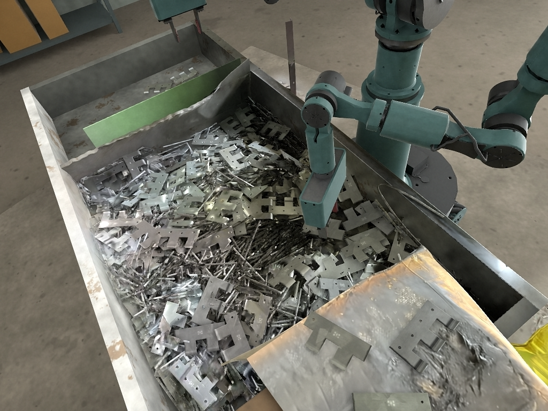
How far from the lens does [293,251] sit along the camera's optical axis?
0.798 m

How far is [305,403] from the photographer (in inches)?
18.82

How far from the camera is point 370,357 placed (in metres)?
0.501

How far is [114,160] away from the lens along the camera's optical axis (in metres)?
1.067

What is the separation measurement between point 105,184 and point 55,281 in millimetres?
726

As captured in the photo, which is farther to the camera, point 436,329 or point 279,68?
point 279,68

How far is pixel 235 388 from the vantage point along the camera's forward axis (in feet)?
2.173

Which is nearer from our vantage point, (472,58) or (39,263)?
(39,263)

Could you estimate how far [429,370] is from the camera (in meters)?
0.490

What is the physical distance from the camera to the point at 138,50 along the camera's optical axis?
4.200ft

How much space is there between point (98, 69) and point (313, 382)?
1.245 m

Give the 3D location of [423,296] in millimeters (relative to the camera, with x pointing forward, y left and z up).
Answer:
(547, -231, -141)

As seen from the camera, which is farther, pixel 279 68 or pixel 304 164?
pixel 279 68

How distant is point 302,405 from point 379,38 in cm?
74.8

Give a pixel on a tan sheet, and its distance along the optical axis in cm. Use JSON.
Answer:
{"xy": [453, 372], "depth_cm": 48.6}

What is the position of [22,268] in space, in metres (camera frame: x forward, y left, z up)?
(1.546, 1.097, -0.277)

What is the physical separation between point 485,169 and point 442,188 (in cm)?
53.0

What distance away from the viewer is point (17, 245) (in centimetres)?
162.6
